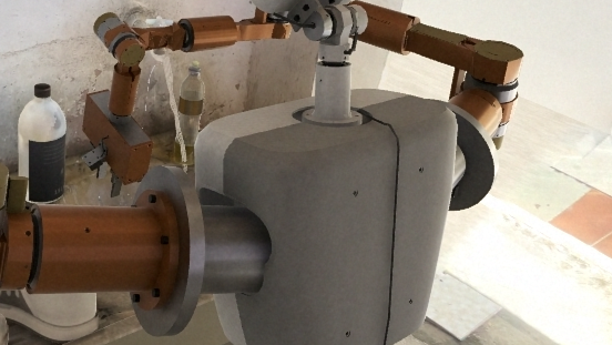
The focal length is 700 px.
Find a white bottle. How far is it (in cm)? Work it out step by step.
Location: (41, 121)
Endpoints: (19, 149), (65, 149)
Size in the image = 65 − 19 = 46 px
True size ≈ 9.0 cm
Distance = focal length × true size / size in the image = 700 × 9.0 / 46 = 137.0 cm
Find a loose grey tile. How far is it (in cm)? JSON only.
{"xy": [463, 311], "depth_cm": 260.4}
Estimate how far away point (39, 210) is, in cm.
63.6
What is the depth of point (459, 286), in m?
2.738
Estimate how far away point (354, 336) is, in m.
0.762
